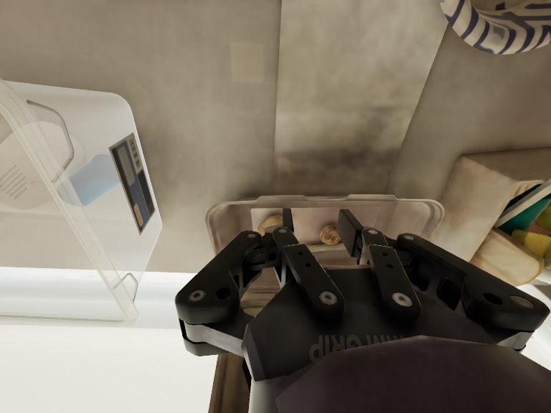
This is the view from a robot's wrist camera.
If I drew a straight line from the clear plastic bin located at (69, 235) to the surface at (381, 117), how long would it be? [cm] 37.3
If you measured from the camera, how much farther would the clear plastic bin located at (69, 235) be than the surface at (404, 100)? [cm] 6.4
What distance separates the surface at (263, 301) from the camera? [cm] 27.1
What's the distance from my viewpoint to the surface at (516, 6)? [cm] 14.3
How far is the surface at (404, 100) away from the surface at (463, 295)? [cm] 16.8
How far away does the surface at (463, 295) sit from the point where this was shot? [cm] 8.6
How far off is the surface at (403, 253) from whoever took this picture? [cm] 11.5
